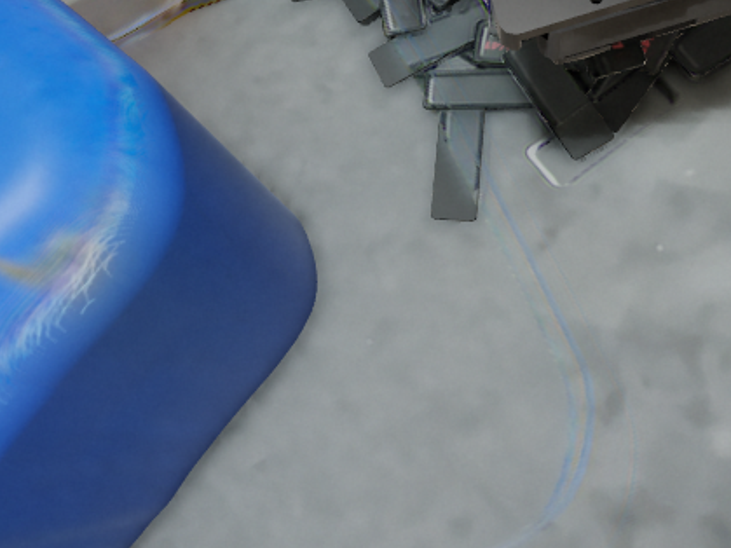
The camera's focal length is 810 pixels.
**Question:** Give me the direct distance from the black label seen at (410, 7) to point (543, 421).
[a] 11.5 centimeters
[b] 22.7 centimeters
**Answer:** [b] 22.7 centimeters

**Question:** Between point (42, 124) and point (342, 126), which is at greater depth?
[a] point (42, 124)
[b] point (342, 126)
**Answer:** [b] point (342, 126)

**Question:** the depth at point (543, 421)?
[a] 18.8 centimeters
[b] 89.9 centimeters
[c] 196.9 centimeters
[d] 41.1 centimeters
**Answer:** [d] 41.1 centimeters

**Question:** In this image, which is closer: point (719, 0) or point (478, 39)?
[a] point (478, 39)
[b] point (719, 0)
**Answer:** [b] point (719, 0)

**Question:** dist point (478, 39) to point (342, 126)?
[a] 17.8 centimeters
[b] 8.5 centimeters
**Answer:** [b] 8.5 centimeters

**Question:** How far away does the black label seen at (410, 7) sit from the point where this was shot?
[a] 44.7 centimeters
[b] 21.3 centimeters
**Answer:** [a] 44.7 centimeters

**Question:** What's the camera depth reading for point (339, 299)?
[a] 18.7 centimeters
[b] 12.2 centimeters
[c] 43.7 centimeters
[d] 28.6 centimeters
**Answer:** [c] 43.7 centimeters

**Question:** In this picture, how far from the camera is point (660, 56)?
[a] 72.9 centimeters
[b] 42.6 centimeters
**Answer:** [b] 42.6 centimeters

